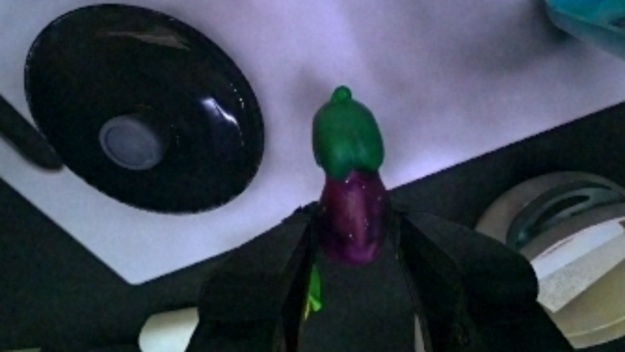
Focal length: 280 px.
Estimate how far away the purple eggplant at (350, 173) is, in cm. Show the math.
Actual span ≈ 7.6 cm
Endpoints: (347, 87), (355, 264)
Apparent span = √((355 - 347)² + (264 - 87)²) = 177 px
Depth = focal length · actual span / apparent span = 280 · 7.6 / 177 = 12.0 cm
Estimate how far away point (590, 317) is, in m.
0.20
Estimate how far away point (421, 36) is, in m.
0.14
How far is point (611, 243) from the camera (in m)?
0.18
